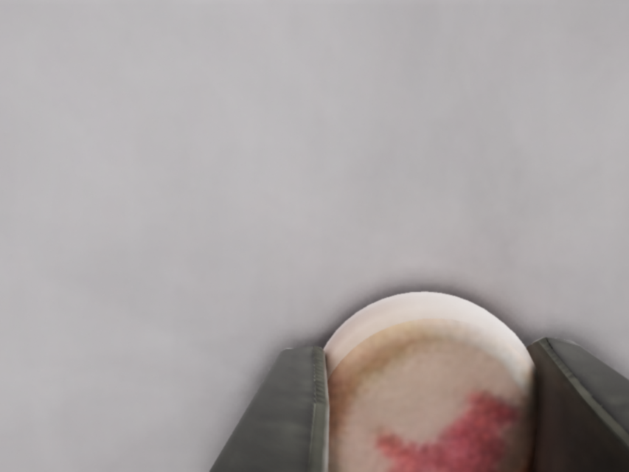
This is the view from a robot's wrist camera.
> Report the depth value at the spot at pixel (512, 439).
3.1 inches
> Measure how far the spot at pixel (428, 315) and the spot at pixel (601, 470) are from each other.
0.9 inches
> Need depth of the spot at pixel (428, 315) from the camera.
3.0 inches
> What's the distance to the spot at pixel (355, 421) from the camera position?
3.1 inches
